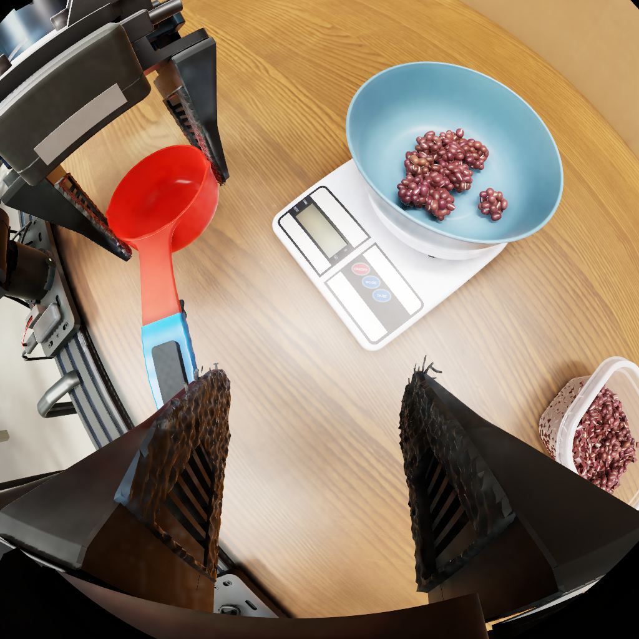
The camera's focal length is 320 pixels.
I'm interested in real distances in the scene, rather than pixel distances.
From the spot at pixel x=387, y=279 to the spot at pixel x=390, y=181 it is 8.4 cm.
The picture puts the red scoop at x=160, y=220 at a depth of 17.5 cm.
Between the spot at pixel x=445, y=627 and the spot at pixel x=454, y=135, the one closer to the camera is the spot at pixel x=445, y=627.
